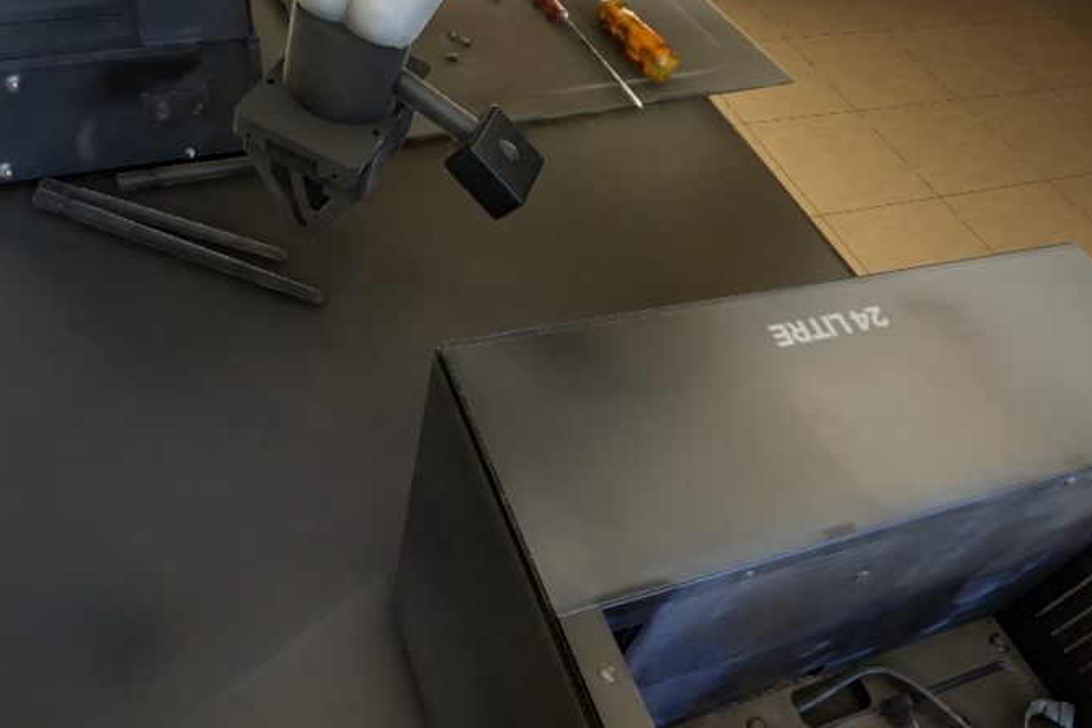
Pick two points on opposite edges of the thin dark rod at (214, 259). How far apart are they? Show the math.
Actual span ≈ 20.8 cm
Edge pixels: (34, 195), (321, 298)
Span in pixels = √((321 − 34)² + (298 − 195)²) = 305 px
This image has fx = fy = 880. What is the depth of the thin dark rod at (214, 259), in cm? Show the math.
Distance = focal length × actual span ÷ span in pixels = 880 × 20.8 ÷ 305 = 60.0 cm
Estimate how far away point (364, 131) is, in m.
0.431
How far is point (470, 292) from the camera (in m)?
0.596
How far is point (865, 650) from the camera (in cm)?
43.4
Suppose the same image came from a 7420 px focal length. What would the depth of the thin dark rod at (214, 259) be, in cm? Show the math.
Distance = focal length × actual span ÷ span in pixels = 7420 × 20.8 ÷ 305 = 506.0 cm
